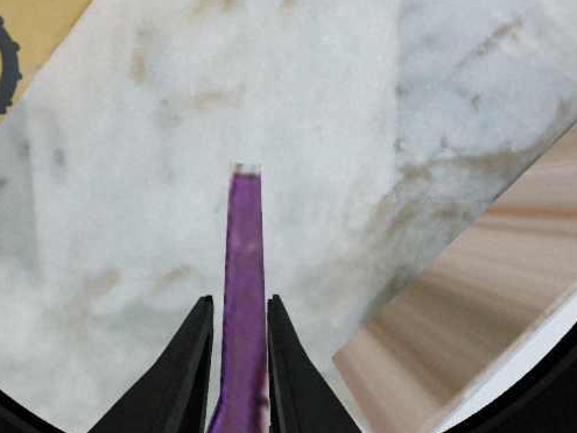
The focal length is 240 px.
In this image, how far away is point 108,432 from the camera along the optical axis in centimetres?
4.4

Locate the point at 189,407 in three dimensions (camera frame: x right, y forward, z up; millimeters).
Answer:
(-38, 78, -70)

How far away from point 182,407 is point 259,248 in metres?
0.06

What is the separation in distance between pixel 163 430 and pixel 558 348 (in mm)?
66

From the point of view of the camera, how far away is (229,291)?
9.8cm

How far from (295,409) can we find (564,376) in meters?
0.06

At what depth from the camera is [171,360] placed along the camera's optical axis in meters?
0.06

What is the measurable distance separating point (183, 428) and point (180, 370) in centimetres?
3.5

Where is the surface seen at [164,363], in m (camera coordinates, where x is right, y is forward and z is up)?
(-0.038, 0.062, -0.044)

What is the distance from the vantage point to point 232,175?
0.10 meters

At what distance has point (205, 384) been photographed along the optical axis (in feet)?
0.28

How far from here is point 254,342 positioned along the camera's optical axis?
9.7 centimetres

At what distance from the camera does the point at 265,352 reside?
0.10 m

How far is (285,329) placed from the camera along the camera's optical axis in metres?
0.08
